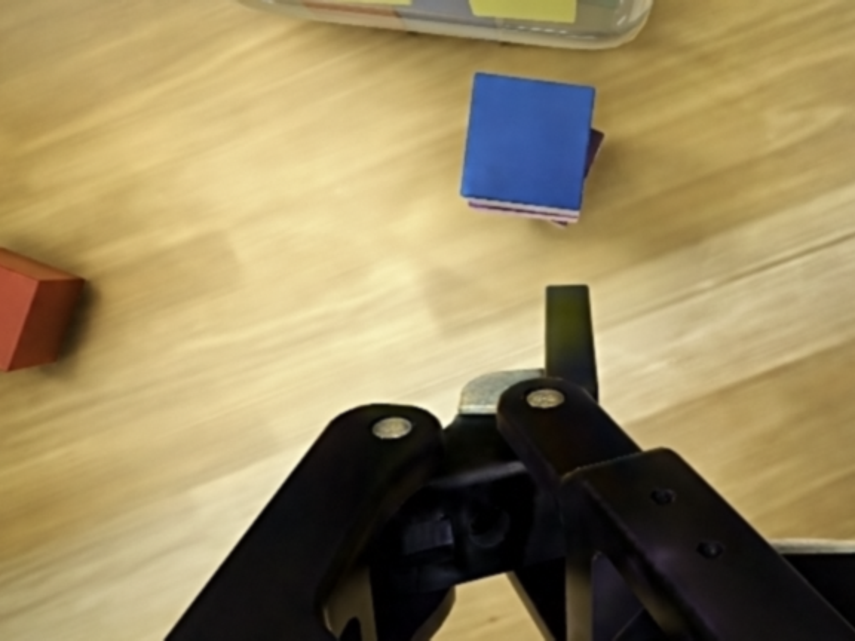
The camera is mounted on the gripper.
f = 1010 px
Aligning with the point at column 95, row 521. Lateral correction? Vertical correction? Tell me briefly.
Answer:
Just 16.6 cm left and 9.8 cm down.
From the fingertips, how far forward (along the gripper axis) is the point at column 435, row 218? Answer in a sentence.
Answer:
It's 10.9 cm.
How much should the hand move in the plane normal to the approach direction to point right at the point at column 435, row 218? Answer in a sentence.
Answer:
Shift 6.8 cm left and 1.9 cm down.
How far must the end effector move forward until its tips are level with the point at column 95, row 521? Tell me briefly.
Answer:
Still 7.7 cm.
